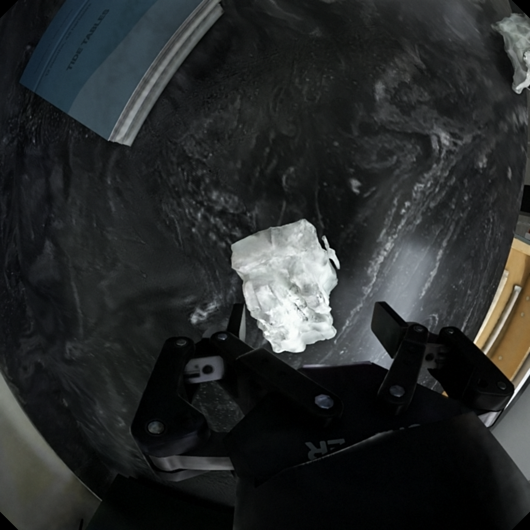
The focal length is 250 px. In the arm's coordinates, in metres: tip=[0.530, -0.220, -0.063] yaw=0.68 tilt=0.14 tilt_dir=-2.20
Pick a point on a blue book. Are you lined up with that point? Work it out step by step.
Blue book: pixel (86, 74)
Where the gripper would land: (307, 289)
Error right in the image ≈ -0.195 m
Error up in the image ≈ 0.199 m
Image right, in the arm's axes = (cos(yaw), sin(yaw)) = (cos(0.68), sin(0.68)) = (0.778, 0.629)
Image up, in the arm's axes = (-sin(yaw), cos(yaw)) = (-0.629, 0.778)
Move = error right × image right + error up × image up = -0.195 × (0.778, 0.629) + 0.199 × (-0.629, 0.778) = (-0.277, 0.032) m
New position = tip + move = (0.530, -0.220) + (-0.277, 0.032) = (0.253, -0.188) m
Distance to move = √((-0.277)² + 0.032²) = 0.279 m
Lined up (within 0.02 m)? 0.279 ≥ 0.02, so no
